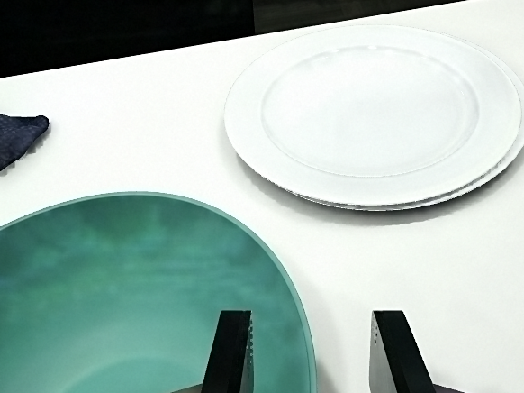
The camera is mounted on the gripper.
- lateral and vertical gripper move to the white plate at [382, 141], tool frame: right: 5.2 cm, up: 1.3 cm
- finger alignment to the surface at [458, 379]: right: 6.4 cm, down: 6.1 cm
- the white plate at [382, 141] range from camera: 30.6 cm
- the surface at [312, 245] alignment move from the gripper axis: right: 0.7 cm, down: 3.2 cm
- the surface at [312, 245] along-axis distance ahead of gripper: 13.4 cm
